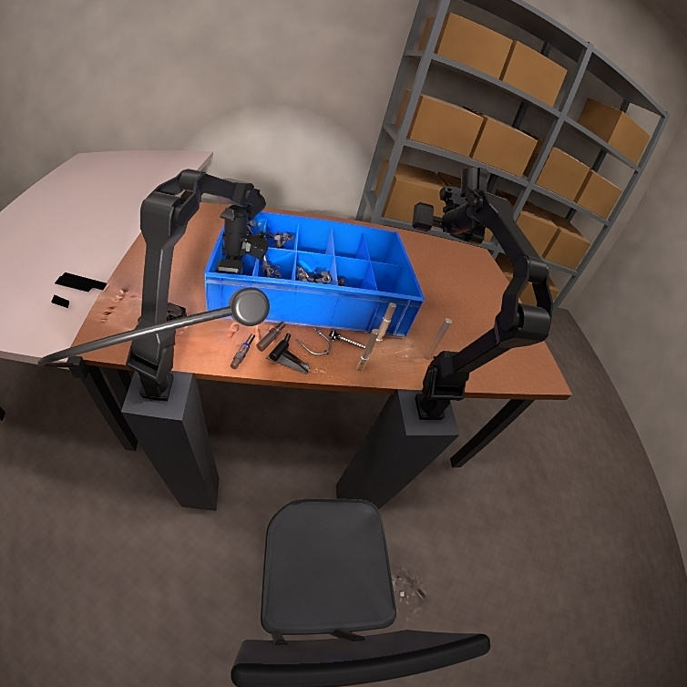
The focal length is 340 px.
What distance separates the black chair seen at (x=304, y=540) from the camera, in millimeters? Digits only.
795

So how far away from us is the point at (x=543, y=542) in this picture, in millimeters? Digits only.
1299

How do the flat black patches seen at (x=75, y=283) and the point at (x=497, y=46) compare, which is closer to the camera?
flat black patches seen at (x=75, y=283)

